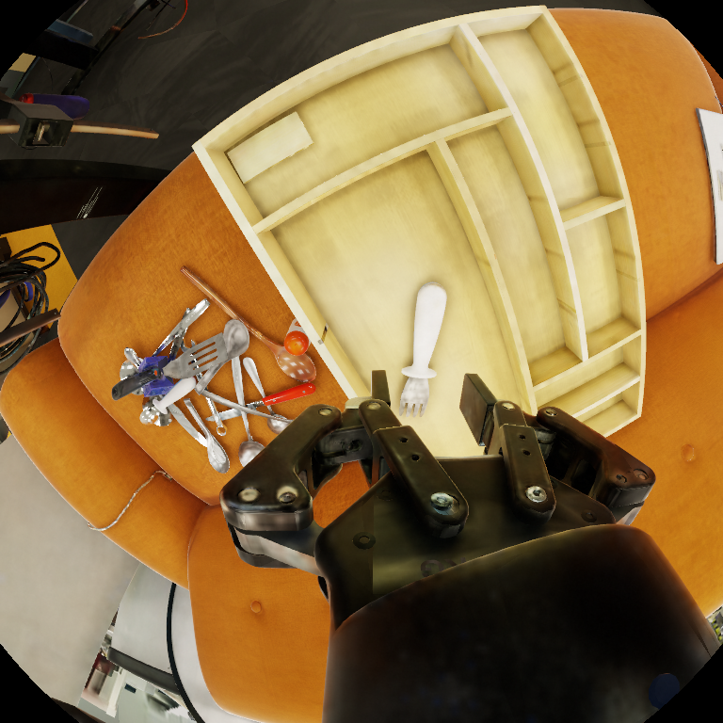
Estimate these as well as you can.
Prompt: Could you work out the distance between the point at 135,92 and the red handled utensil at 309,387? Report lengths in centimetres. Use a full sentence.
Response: Going straight from the point at 135,92 to the red handled utensil at 309,387 covers 107.4 cm.

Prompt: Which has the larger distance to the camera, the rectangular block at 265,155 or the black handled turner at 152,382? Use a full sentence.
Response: Of the rectangular block at 265,155 and the black handled turner at 152,382, the more remote from the camera is the black handled turner.

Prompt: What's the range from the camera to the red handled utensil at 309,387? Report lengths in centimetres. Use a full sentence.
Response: The red handled utensil at 309,387 has a depth from the camera of 42.4 cm.

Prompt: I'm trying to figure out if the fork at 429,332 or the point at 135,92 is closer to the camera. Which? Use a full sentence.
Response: Depth-wise, of the fork at 429,332 and the point at 135,92, the nearer is the fork at 429,332.

